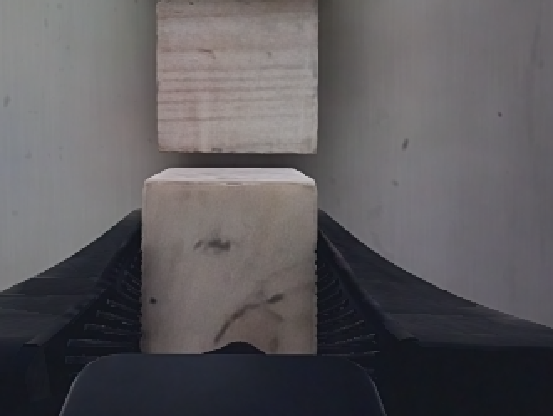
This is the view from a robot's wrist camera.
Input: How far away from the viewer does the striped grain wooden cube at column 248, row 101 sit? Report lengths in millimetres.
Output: 130
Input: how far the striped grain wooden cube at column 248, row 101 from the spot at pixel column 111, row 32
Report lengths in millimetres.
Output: 84
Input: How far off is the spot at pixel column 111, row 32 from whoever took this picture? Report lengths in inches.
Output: 6.6
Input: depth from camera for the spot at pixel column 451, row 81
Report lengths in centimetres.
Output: 18.6
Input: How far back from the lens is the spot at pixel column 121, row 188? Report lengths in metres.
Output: 0.180
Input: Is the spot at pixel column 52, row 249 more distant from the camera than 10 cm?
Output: Yes
